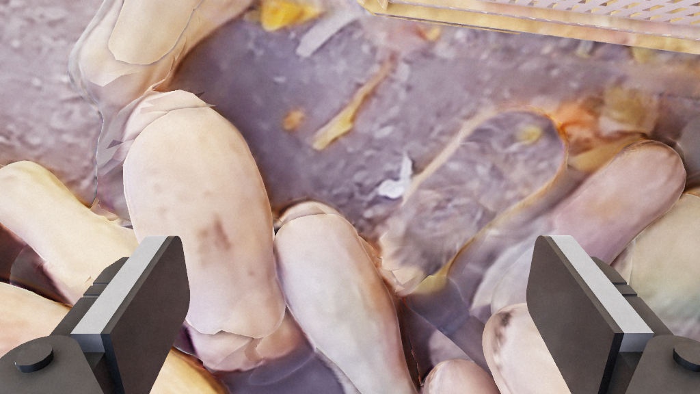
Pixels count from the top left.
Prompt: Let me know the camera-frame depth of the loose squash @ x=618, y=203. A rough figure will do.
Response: That's 51 centimeters.

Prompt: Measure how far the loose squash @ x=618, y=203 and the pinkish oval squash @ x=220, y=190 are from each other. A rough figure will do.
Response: They're about 42 centimeters apart.

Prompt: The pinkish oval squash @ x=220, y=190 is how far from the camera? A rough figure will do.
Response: Roughly 52 centimeters from the viewpoint.

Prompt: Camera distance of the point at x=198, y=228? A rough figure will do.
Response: 52 centimeters from the camera.

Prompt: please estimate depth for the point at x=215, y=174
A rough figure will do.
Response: It's 52 centimeters away.

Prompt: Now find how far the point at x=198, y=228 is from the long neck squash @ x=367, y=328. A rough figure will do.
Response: The distance is about 22 centimeters.

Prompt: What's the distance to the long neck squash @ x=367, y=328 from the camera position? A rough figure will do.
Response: Around 56 centimeters.

